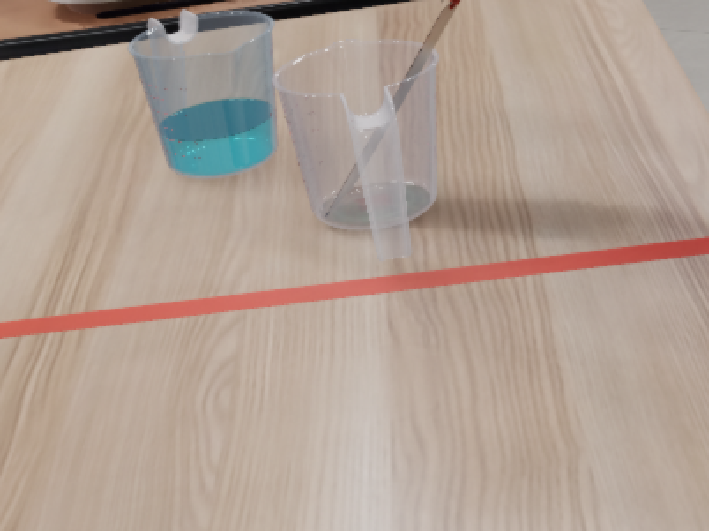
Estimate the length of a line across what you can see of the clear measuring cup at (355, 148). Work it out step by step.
Actual size: about 8.0 cm
Endpoints: (294, 148), (437, 150)
Size in pixels = sqrt((437 - 294)^2 + (150 - 148)^2) = 143 px
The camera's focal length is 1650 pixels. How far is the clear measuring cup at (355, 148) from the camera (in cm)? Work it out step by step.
Depth = focal length * actual size / size in pixels = 1650 * 8.0 / 143 = 92.3 cm
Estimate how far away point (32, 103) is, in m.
1.276
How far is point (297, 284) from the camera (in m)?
0.887
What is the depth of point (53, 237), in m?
1.010
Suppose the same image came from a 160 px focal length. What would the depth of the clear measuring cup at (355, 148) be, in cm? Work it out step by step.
Depth = focal length * actual size / size in pixels = 160 * 8.0 / 143 = 9.0 cm
